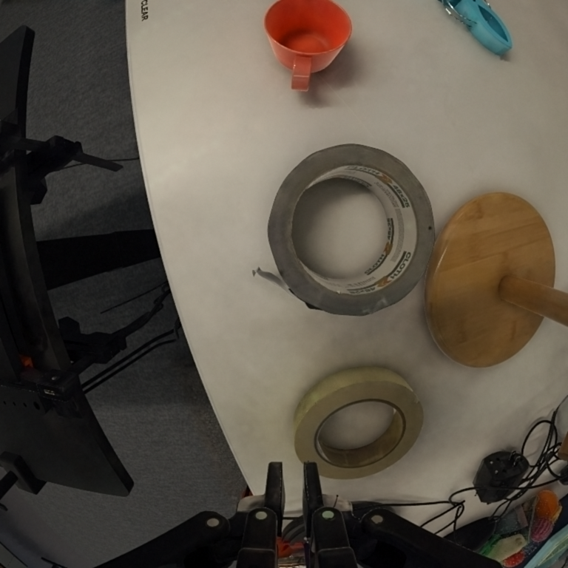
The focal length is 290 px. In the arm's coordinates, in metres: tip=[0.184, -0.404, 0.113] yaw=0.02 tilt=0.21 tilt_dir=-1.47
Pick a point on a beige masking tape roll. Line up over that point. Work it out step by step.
Beige masking tape roll: at (323, 394)
Where the gripper would land: (286, 378)
Offset right in the image: about 0.028 m
Offset up in the image: about -0.003 m
Image right, in the arm's axes = (cos(yaw), sin(yaw)) = (cos(0.02), sin(0.02)) = (1.000, 0.020)
Image up, in the arm's axes = (-sin(yaw), cos(yaw)) = (-0.020, 1.000)
Move = offset right * image right + offset up * image up = 0.028 * (1.000, 0.020) + (-0.003) * (-0.020, 1.000) = (0.028, -0.002) m
Target = tip + move = (0.184, -0.404) + (0.028, -0.002) = (0.212, -0.406) m
Length of the move = sqrt(0.028^2 + (-0.002)^2) = 0.028 m
Lined up before the move (within 0.02 m)? 0.028 >= 0.02, so no
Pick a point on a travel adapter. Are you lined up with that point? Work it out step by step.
Travel adapter: at (505, 464)
Where the gripper would land: (286, 378)
Offset right in the image: about 0.275 m
Offset up in the image: about -0.146 m
Image right, in the arm's axes = (cos(yaw), sin(yaw)) = (cos(0.02), sin(0.02)) = (1.000, 0.020)
Image up, in the arm's axes = (-sin(yaw), cos(yaw)) = (-0.020, 1.000)
Move = offset right * image right + offset up * image up = 0.275 * (1.000, 0.020) + (-0.146) * (-0.020, 1.000) = (0.278, -0.140) m
Target = tip + move = (0.184, -0.404) + (0.278, -0.140) = (0.462, -0.544) m
Length of the move = sqrt(0.278^2 + (-0.140)^2) = 0.311 m
Lined up (within 0.02 m)? 0.311 >= 0.02, so no
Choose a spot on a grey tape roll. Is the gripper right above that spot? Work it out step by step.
Grey tape roll: at (390, 278)
Where the gripper would land: (286, 378)
Offset right in the image: about 0.063 m
Offset up in the image: about 0.093 m
Image right, in the arm's axes = (cos(yaw), sin(yaw)) = (cos(0.02), sin(0.02)) = (1.000, 0.020)
Image up, in the arm's axes = (-sin(yaw), cos(yaw)) = (-0.020, 1.000)
Move = offset right * image right + offset up * image up = 0.063 * (1.000, 0.020) + 0.093 * (-0.020, 1.000) = (0.061, 0.094) m
Target = tip + move = (0.184, -0.404) + (0.061, 0.094) = (0.245, -0.310) m
Length of the move = sqrt(0.061^2 + 0.094^2) = 0.112 m
Lined up (within 0.02 m)? 0.112 >= 0.02, so no
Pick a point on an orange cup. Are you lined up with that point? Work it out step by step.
Orange cup: at (325, 22)
Where the gripper would land: (286, 378)
Offset right in the image: about 0.028 m
Offset up in the image: about 0.285 m
Image right, in the arm's axes = (cos(yaw), sin(yaw)) = (cos(0.02), sin(0.02)) = (1.000, 0.020)
Image up, in the arm's axes = (-sin(yaw), cos(yaw)) = (-0.020, 1.000)
Move = offset right * image right + offset up * image up = 0.028 * (1.000, 0.020) + 0.285 * (-0.020, 1.000) = (0.022, 0.286) m
Target = tip + move = (0.184, -0.404) + (0.022, 0.286) = (0.206, -0.118) m
Length of the move = sqrt(0.022^2 + 0.286^2) = 0.287 m
Lined up (within 0.02 m)? 0.287 >= 0.02, so no
